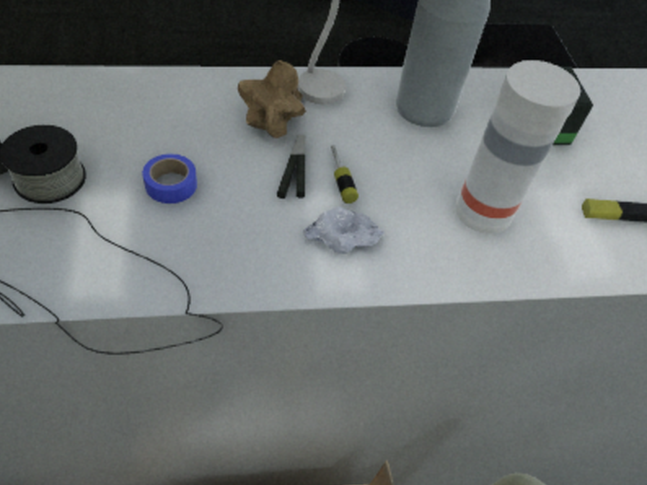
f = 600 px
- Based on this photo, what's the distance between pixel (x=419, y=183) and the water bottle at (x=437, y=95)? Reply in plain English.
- ~0.131 meters
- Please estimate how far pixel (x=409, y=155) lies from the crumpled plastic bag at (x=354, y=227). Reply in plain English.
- About 0.172 meters.
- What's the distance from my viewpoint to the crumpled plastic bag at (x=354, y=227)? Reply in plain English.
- Close to 0.746 meters.
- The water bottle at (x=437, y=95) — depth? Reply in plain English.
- Approximately 0.853 meters.
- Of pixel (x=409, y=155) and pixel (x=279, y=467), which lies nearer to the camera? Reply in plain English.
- Pixel (x=409, y=155) sits closer.
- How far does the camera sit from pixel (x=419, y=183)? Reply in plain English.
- Around 0.822 meters.
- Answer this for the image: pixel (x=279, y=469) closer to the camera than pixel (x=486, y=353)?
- No
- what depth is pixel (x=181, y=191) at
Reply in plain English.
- The depth is 0.746 meters.
